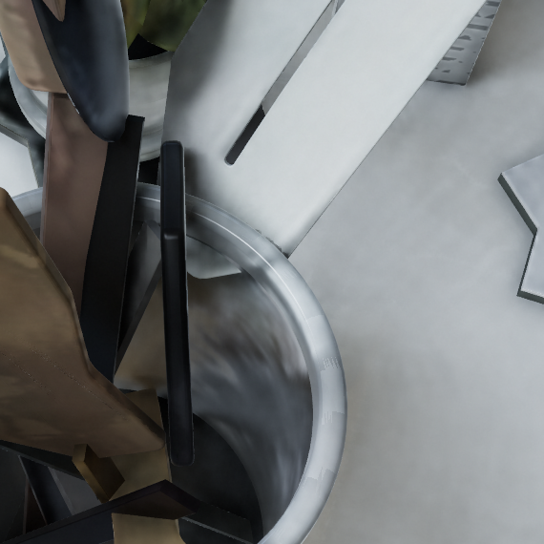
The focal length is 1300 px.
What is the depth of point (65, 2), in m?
0.329
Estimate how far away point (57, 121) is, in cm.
37.2
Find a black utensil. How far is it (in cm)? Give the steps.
Position in the image: (184, 440)
Edge pixels: (170, 140), (181, 466)
Size in the image = √((181 - 170)² + (466 - 140)²) = 326 px
Actual size ≈ 9.6 cm
Depth = focal length × actual size / size in the image = 1300 × 9.6 / 326 = 38.3 cm
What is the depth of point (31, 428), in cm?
39.0
